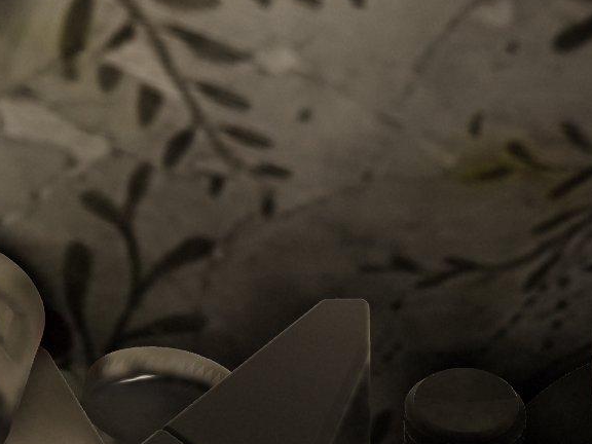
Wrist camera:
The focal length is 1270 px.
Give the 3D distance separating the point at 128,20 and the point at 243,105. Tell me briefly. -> About 1.3 cm, straight-line.
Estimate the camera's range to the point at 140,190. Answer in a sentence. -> The camera is 12.3 cm from the point at 140,190.
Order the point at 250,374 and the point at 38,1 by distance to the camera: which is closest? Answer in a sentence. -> The nearer one is the point at 250,374.
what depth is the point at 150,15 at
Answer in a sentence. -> The camera is 11.0 cm from the point at 150,15.
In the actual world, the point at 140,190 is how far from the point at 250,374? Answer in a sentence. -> I get 3.9 cm.
